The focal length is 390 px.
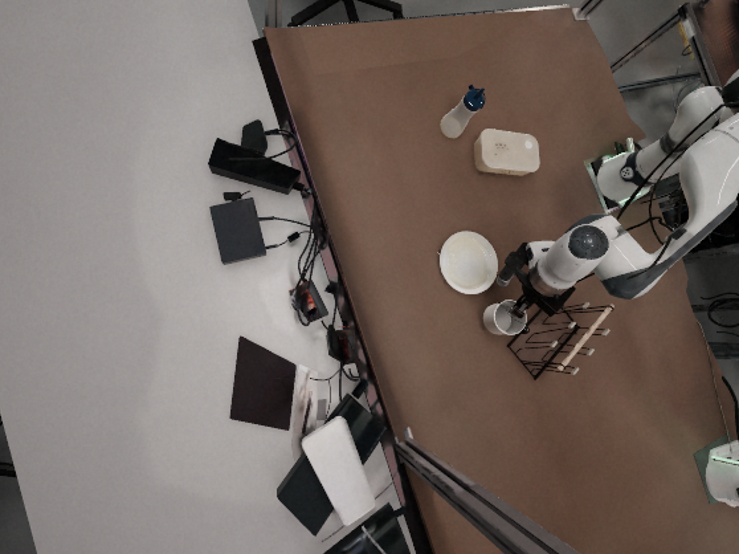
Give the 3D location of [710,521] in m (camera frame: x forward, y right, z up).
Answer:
(1.213, 1.095, -0.783)

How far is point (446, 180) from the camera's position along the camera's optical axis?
1.168 m

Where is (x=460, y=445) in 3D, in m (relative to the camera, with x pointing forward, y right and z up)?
(1.060, 0.249, -0.459)

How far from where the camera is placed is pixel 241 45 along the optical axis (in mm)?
1094

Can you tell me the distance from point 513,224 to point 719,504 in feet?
3.739

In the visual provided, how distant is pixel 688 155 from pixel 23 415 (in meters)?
1.422

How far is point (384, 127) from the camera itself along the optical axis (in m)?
1.146

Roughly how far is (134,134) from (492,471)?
1278 millimetres

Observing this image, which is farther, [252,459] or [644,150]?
[644,150]

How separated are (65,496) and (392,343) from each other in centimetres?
78.0

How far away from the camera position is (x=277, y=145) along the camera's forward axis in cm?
107.7

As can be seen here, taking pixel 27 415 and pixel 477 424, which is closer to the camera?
pixel 27 415

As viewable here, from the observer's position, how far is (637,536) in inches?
45.08

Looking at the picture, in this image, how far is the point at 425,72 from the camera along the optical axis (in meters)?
1.206

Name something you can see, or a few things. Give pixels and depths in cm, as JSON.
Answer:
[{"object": "white plate", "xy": [461, 265], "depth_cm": 113.1}, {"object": "black cup rack", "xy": [542, 350], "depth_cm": 115.6}, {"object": "translucent sauce bottle", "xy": [458, 118], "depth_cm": 110.8}, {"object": "white rectangular slab", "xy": [356, 501], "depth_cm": 91.5}, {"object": "flat box", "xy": [248, 239], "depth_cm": 99.1}]

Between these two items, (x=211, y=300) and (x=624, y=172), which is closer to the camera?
(x=211, y=300)

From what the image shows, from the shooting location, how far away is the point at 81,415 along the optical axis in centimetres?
88.8

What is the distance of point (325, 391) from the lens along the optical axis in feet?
3.319
